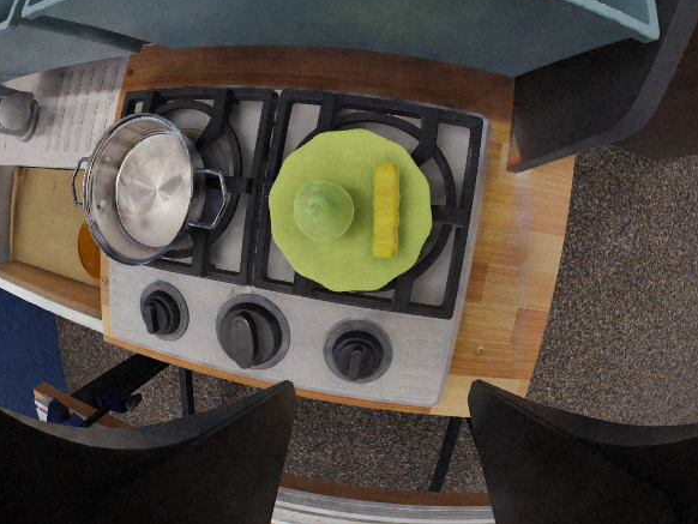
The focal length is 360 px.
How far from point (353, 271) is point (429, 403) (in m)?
0.121

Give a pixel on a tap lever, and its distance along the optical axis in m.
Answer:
[18, 101], 0.211 m

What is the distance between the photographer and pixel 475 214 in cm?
22.4

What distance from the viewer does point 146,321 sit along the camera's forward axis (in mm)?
237

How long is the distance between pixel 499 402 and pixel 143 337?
0.931ft

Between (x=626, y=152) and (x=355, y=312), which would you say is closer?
(x=355, y=312)

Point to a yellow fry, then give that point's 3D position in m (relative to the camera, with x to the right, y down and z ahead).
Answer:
(383,202), at (0.019, -0.033, 0.192)

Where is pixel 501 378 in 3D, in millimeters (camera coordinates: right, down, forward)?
(119, 93, 251)

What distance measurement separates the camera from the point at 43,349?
82.5cm

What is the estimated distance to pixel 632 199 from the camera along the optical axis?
691mm

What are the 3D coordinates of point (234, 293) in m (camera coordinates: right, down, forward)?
(-0.084, 0.023, 0.249)

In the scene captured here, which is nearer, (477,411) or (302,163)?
(477,411)

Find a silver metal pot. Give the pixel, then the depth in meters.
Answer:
(156, 172), 0.221 meters

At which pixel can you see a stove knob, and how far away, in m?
(258, 345), 0.240 m

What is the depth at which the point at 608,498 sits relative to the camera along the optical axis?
3.4 cm

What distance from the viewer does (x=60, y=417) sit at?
0.276m

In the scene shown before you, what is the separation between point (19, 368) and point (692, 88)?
165.2 cm

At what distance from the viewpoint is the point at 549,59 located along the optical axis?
0.408 feet

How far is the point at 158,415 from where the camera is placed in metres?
0.918

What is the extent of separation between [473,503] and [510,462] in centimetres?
29.6

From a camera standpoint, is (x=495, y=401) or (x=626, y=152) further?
(x=626, y=152)

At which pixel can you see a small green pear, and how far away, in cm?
[328, 215], 17.2 cm
